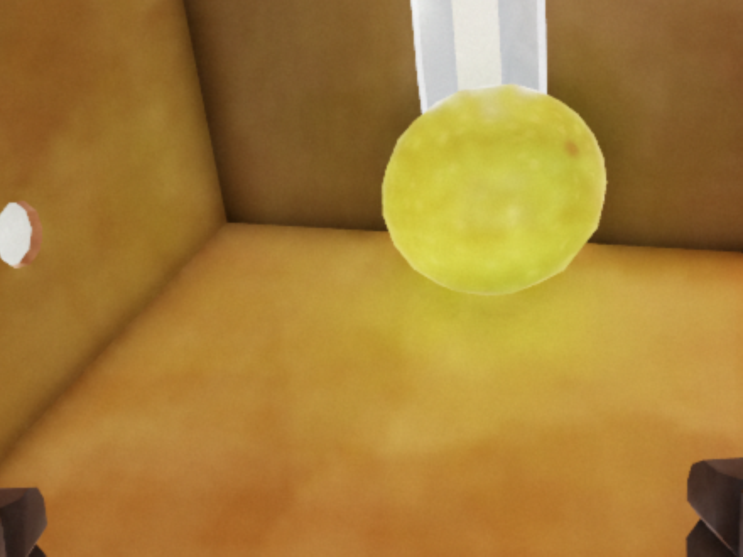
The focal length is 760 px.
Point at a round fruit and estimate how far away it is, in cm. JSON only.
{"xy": [522, 161], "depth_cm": 17.2}
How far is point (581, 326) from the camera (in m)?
0.194
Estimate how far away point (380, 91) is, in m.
0.231
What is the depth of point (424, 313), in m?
0.208
